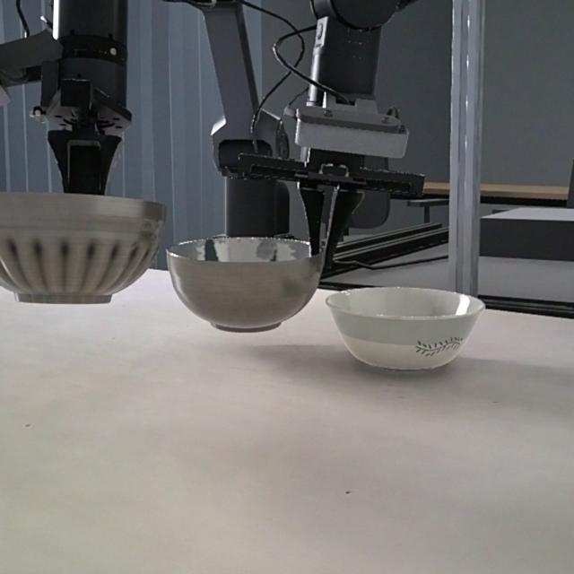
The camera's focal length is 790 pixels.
**From the camera, how far is the pale green bowl near column 402, row 313 in cm?**
The pale green bowl near column 402, row 313 sits about 71.8 centimetres away.

**Please report the distance between the lens and the steel bowl near column 245, row 282. [cm]**
64.4 centimetres, roughly.

**Guess how far pixel column 137, row 425 is from the lens. [cm]**
That's 51.2 centimetres.

